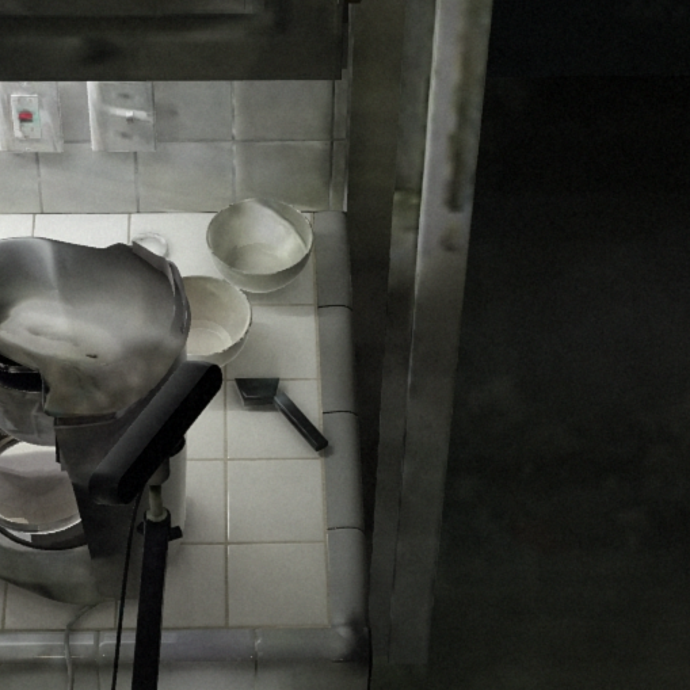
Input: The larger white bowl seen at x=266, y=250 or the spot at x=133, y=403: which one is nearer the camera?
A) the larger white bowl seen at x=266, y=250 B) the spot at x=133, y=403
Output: B)
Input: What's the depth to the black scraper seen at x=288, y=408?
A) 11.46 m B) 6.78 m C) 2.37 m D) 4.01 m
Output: C)
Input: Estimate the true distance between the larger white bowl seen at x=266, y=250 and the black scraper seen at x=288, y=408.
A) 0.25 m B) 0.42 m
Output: A)
